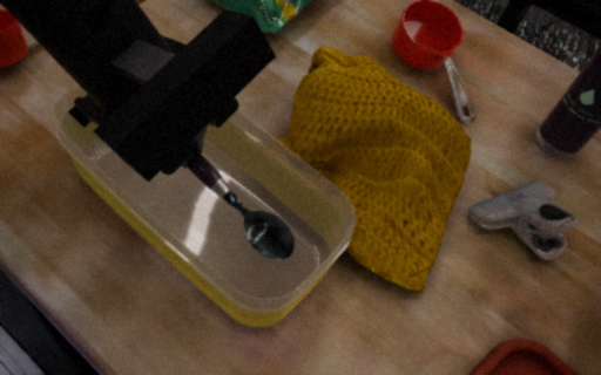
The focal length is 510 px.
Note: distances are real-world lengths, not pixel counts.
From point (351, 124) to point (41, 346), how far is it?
3.850 feet

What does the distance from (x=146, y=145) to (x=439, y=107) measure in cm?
29.0

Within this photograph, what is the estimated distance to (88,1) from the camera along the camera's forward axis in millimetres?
257

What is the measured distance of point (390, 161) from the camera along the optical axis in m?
0.427

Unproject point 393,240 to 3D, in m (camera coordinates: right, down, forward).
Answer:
(0.076, 0.043, 0.411)

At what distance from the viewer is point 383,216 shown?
415 mm

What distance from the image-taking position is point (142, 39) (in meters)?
0.285

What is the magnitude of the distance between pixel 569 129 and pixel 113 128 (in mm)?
436

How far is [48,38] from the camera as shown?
0.865 feet

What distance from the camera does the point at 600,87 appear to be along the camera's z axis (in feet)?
1.479

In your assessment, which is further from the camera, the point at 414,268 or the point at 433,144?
the point at 433,144

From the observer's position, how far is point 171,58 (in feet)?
0.824

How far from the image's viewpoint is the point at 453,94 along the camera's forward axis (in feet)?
1.754

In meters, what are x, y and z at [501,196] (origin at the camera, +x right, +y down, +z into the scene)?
(0.185, 0.008, 0.465)

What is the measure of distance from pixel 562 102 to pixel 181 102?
406 mm

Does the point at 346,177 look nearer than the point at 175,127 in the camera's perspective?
No

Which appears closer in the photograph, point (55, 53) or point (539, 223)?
point (55, 53)
